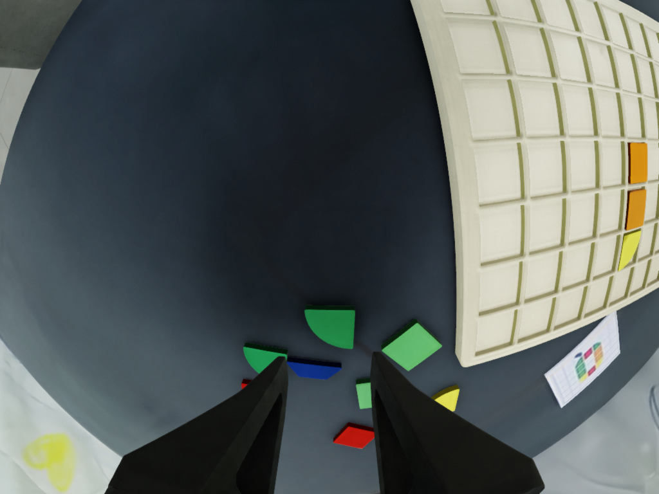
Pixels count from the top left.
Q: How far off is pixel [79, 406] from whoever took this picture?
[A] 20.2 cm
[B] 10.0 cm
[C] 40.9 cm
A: A
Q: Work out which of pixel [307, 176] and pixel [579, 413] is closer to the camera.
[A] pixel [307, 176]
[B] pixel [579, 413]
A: A
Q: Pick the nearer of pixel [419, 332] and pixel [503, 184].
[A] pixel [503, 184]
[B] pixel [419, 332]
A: A
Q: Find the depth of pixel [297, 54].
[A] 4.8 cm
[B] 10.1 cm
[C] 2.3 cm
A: B
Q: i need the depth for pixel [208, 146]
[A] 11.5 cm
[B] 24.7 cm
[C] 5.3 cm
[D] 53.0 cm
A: A
